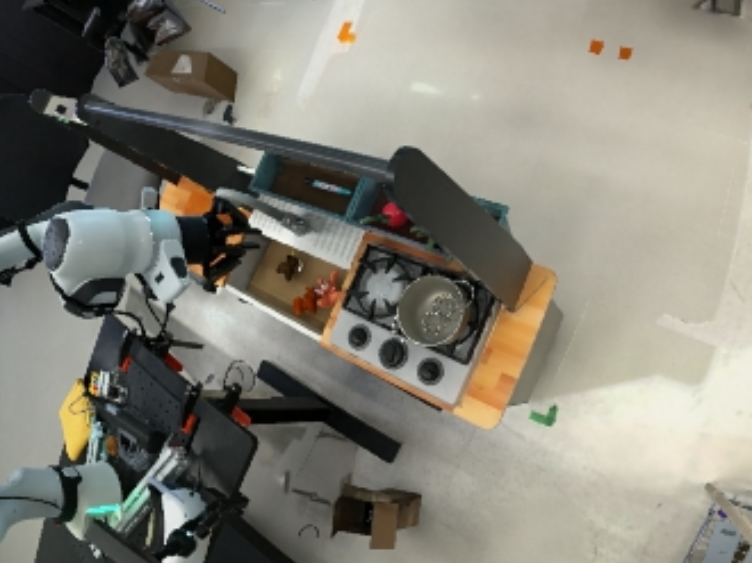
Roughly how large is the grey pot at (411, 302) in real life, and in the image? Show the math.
Actual size ≈ 12.4 cm
Edges: (425, 345), (441, 275)
Size in the image = sqrt((441 - 425)^2 + (345 - 275)^2) = 72 px
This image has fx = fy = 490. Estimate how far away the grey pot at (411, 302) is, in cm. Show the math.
Distance from the camera = focal length * actual size / size in the image = 490 * 12.4 / 72 = 84.4 cm
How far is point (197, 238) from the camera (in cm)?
68.2
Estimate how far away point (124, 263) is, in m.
0.598
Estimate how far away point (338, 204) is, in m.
0.892
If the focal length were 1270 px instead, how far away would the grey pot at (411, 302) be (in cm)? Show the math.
Distance from the camera = focal length * actual size / size in the image = 1270 * 12.4 / 72 = 218.7 cm
